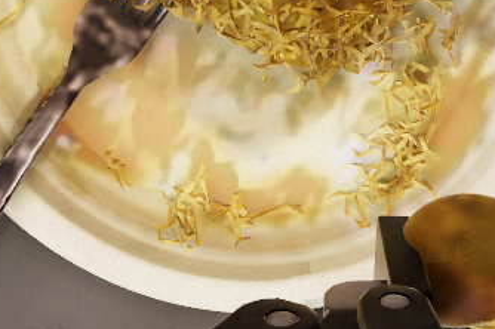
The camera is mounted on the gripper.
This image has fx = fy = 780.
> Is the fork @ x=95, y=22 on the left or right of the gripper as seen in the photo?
left
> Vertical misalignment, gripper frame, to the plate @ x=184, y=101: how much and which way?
up: 0.1 cm
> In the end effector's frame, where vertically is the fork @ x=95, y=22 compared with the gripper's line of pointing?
up: 2.9 cm
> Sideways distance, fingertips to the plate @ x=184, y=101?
left: 8.1 cm
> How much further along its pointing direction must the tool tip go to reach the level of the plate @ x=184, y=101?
11.9 cm
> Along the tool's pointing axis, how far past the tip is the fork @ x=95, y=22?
11.3 cm
